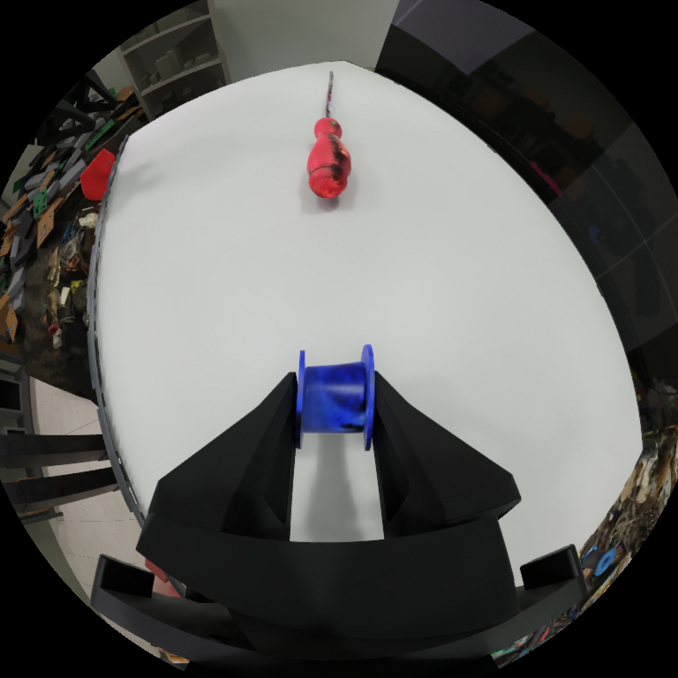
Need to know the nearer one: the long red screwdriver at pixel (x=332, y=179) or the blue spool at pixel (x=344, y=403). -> the blue spool
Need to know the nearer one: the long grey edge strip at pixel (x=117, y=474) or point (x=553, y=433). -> the long grey edge strip at pixel (x=117, y=474)
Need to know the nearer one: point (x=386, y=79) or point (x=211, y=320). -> point (x=211, y=320)
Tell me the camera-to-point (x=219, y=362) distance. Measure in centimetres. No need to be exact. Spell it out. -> sixteen centimetres
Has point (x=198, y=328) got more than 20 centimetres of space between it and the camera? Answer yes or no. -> no
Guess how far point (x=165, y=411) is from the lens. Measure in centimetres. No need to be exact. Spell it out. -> fifteen centimetres
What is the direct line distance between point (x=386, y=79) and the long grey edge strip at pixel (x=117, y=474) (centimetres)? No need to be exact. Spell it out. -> sixty-seven centimetres
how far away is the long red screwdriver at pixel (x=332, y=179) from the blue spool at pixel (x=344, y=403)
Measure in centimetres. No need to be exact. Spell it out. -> sixteen centimetres
